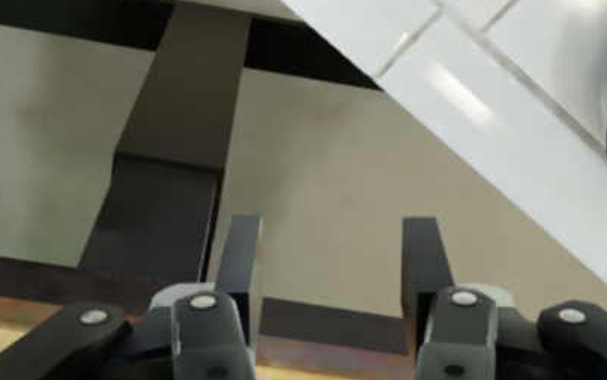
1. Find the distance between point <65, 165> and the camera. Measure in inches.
Approx. 55.4 in
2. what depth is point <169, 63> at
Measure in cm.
Approx. 104.9 cm
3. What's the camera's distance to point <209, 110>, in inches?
Approx. 37.6 in
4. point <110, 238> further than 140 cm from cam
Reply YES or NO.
NO
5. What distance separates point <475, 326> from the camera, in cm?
Approx. 16.2 cm
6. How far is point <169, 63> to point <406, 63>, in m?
Approx. 0.718 m
